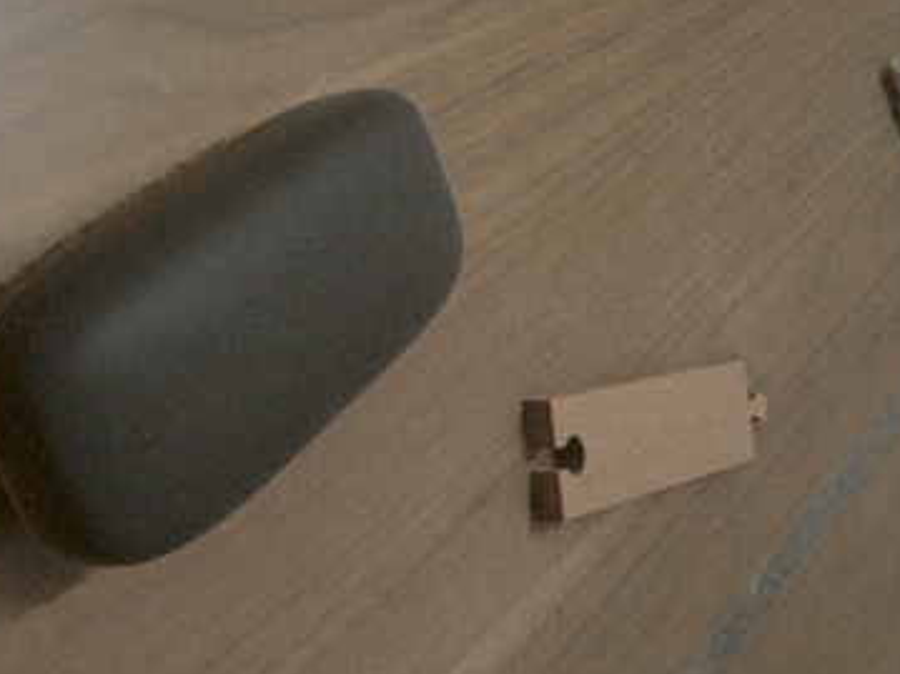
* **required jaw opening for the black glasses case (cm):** 6.7
